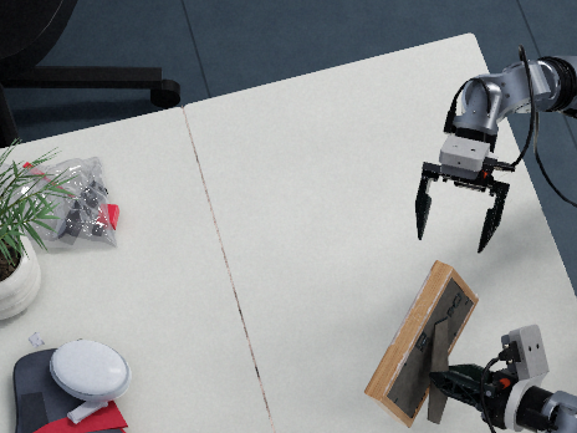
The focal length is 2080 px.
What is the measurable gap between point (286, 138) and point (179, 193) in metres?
0.162

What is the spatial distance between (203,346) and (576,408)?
0.539 m

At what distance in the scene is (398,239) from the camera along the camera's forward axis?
105.07 inches

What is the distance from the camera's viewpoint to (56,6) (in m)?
3.340

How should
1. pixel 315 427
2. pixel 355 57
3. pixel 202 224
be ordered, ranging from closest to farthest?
pixel 315 427 < pixel 202 224 < pixel 355 57

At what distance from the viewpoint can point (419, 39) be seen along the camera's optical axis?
3.847 m

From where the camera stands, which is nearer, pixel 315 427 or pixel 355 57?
pixel 315 427

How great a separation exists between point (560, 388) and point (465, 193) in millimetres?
308

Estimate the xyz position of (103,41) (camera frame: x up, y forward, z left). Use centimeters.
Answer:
(32.8, 390.7, 34.7)

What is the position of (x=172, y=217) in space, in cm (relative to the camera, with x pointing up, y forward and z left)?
(-0.1, 271.7, 15.2)

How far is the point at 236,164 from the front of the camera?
9.035ft

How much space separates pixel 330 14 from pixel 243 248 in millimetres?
1292

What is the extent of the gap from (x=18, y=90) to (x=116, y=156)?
44.41 inches

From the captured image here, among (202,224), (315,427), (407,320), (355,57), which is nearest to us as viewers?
(407,320)

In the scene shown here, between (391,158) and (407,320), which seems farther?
(391,158)

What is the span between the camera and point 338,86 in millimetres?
2810

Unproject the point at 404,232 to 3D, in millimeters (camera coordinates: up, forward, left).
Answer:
(-20, 2674, -149)

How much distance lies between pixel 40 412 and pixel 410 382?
47.8 centimetres

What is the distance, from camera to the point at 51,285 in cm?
267.5

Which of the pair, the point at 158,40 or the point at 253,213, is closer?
the point at 253,213

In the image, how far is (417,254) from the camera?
2654mm

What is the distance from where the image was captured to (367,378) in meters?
2.562

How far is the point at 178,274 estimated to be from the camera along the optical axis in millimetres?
2668
